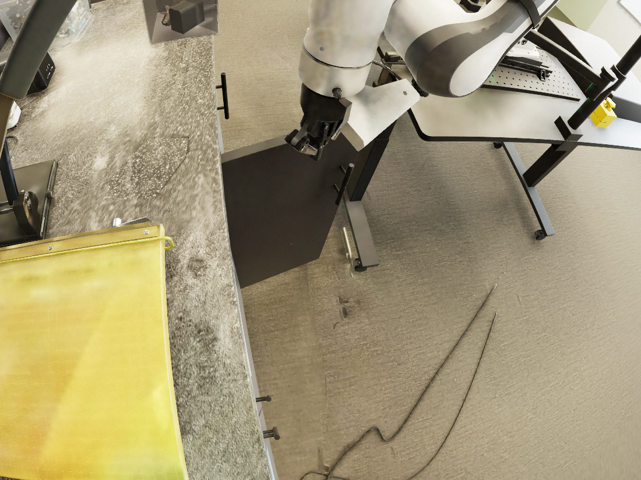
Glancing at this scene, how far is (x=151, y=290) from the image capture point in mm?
360

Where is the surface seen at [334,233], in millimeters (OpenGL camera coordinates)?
(58, 26, -1441)

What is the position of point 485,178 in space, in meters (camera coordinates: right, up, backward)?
(0.872, 0.326, -1.705)

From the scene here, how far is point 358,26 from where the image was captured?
312mm

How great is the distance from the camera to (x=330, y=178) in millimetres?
768

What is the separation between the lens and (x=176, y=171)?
0.486 meters

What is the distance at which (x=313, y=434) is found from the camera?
43.60 inches

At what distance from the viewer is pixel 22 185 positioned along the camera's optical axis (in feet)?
1.372

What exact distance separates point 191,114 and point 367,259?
0.914 metres

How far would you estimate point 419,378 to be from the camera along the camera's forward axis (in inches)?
48.86

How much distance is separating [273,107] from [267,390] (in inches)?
51.81

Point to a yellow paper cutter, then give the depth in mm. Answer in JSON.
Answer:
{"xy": [45, 395], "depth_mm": 287}

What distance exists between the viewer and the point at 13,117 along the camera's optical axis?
18.28 inches

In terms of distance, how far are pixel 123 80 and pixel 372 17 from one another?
50.1 cm

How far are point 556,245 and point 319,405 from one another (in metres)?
1.461

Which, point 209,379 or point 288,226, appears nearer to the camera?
point 209,379

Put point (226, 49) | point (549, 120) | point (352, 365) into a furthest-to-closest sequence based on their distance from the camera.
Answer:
point (226, 49) > point (352, 365) > point (549, 120)

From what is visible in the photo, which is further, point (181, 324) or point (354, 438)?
point (354, 438)
